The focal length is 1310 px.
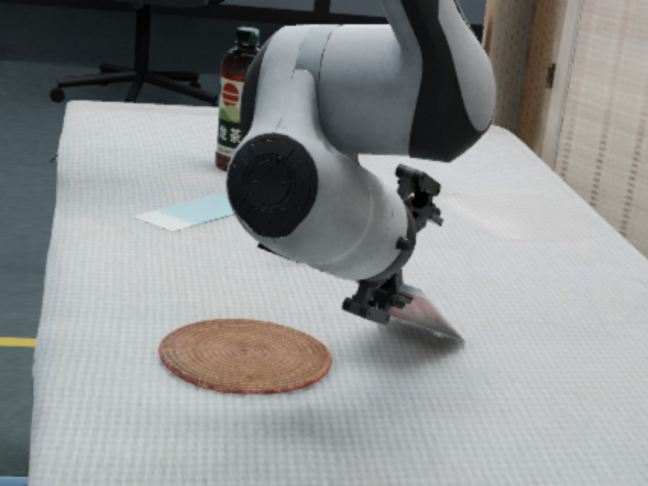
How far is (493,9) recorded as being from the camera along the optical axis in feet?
7.235

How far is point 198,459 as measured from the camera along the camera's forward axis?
3.378ft

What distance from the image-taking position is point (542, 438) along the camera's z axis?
1117 mm

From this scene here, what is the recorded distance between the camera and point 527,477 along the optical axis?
104.8 cm

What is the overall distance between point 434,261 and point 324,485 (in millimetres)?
559

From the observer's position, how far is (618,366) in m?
1.281

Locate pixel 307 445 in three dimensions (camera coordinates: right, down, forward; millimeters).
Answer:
(-14, 165, 1067)

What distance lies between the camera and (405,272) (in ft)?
4.862

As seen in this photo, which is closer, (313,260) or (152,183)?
(313,260)

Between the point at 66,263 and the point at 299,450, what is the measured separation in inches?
17.93

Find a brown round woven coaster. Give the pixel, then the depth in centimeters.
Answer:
[261,371], 118.0 centimeters

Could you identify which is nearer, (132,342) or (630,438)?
(630,438)

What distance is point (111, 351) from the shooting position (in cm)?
120.7

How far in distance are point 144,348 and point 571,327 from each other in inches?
17.82

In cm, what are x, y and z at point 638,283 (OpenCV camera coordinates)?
(37.1, 4.7, 152.4)

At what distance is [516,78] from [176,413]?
1.655 metres

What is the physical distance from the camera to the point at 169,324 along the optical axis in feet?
4.195
